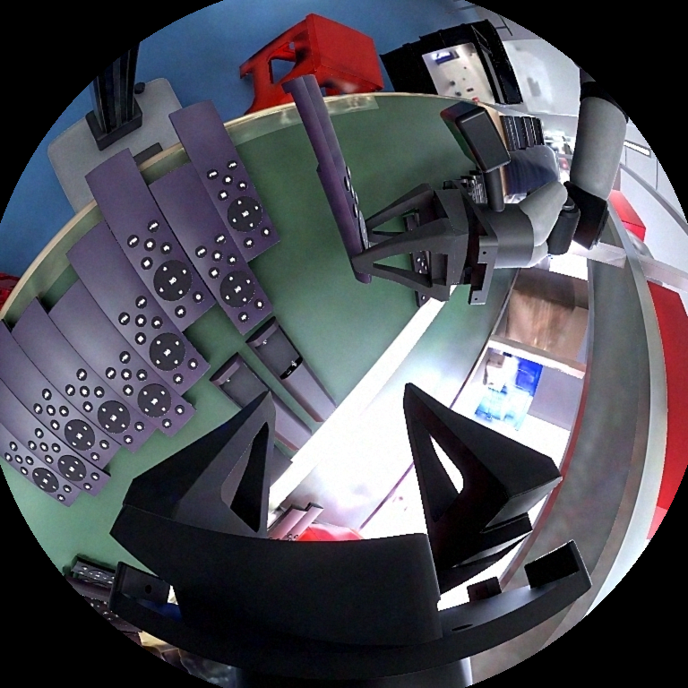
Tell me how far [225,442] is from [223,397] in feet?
0.684

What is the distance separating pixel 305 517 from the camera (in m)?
0.364

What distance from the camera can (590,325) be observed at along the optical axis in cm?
72.2

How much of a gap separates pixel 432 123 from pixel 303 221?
1.309 feet

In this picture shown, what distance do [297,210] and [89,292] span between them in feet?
0.724

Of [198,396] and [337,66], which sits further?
[337,66]

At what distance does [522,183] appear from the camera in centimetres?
65.4

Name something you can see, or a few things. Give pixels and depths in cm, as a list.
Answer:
- dark purple remote housing (330, 181): 13.1 cm

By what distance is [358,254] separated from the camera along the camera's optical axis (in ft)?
0.594

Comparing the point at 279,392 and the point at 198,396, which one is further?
the point at 279,392

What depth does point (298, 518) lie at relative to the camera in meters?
0.351

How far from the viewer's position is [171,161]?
14.1cm

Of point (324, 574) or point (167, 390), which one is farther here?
point (167, 390)

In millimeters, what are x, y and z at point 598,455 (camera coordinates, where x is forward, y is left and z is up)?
(304, -558, -244)

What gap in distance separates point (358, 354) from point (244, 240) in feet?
0.786

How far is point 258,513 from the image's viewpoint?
80mm

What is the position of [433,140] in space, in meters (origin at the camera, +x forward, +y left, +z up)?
(0.365, -0.179, 0.410)

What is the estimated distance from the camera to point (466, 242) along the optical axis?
138 mm
